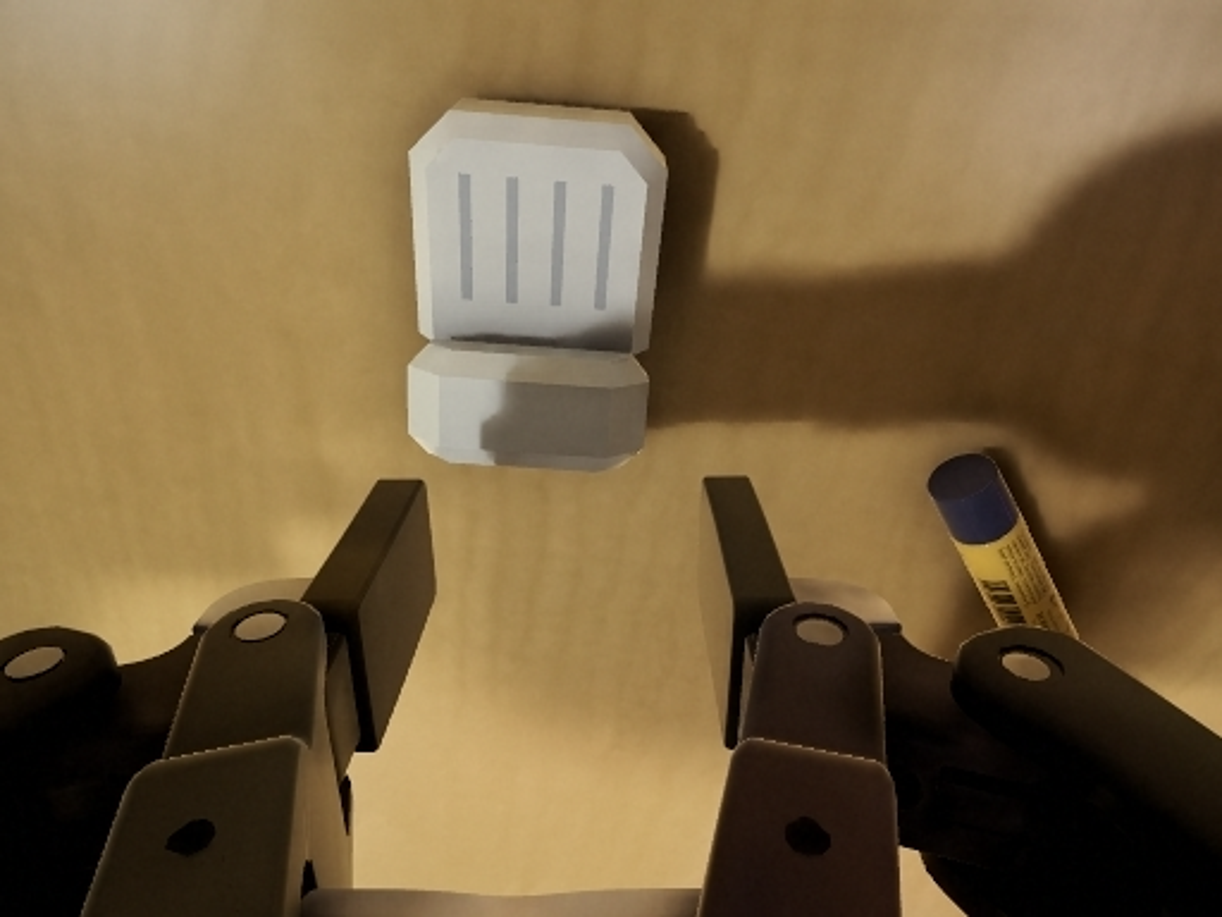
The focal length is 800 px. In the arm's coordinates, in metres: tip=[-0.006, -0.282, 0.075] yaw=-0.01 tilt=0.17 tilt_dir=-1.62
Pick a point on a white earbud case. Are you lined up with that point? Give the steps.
White earbud case: at (550, 361)
Going straight down, the gripper lands at: (573, 464)
Gap right in the picture ≈ -0.004 m
Gap up in the picture ≈ 0.018 m
Picture right, in the arm's axes = (cos(yaw), sin(yaw)) = (cos(-0.01), sin(-0.01)) = (1.000, -0.010)
Picture up, in the arm's axes = (-sin(yaw), cos(yaw)) = (0.010, 1.000)
Move = gap right · picture right + gap up · picture up = -0.004 · (1.000, -0.010) + 0.018 · (0.010, 1.000) = (-0.004, 0.018) m
Goal = tip + move = (-0.006, -0.282) + (-0.004, 0.018) = (-0.010, -0.264) m
Length of the move = √((-0.004)² + 0.018²) = 0.018 m
Lined up (within 0.02 m)? 0.018 < 0.02, so yes
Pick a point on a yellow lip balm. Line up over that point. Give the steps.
Yellow lip balm: at (1022, 579)
Going straight down, the gripper lands at: (573, 464)
Gap right in the picture ≈ 0.102 m
Gap up in the picture ≈ -0.044 m
Picture right, in the arm's axes = (cos(yaw), sin(yaw)) = (cos(-0.01), sin(-0.01)) = (1.000, -0.010)
Picture up, in the arm's axes = (-sin(yaw), cos(yaw)) = (0.010, 1.000)
Move = gap right · picture right + gap up · picture up = 0.102 · (1.000, -0.010) + (-0.044) · (0.010, 1.000) = (0.102, -0.045) m
Goal = tip + move = (-0.006, -0.282) + (0.102, -0.045) = (0.096, -0.327) m
Length of the move = √(0.102² + (-0.045)²) = 0.111 m
Lined up already (within 0.02 m)? 0.111 ≥ 0.02, so no
